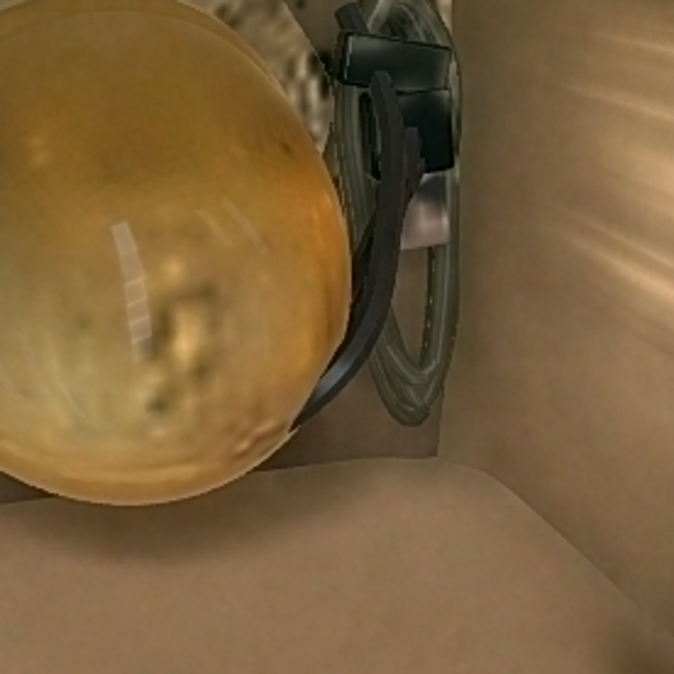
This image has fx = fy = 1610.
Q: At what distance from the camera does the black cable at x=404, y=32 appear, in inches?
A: 10.2 inches
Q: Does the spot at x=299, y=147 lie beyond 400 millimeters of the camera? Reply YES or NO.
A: NO
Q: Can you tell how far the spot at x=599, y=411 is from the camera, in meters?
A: 0.231 meters
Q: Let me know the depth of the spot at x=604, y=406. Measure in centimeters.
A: 23.0 centimeters
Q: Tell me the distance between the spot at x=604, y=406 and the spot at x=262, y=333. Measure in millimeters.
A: 54 millimeters
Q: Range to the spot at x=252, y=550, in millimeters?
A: 246 millimeters
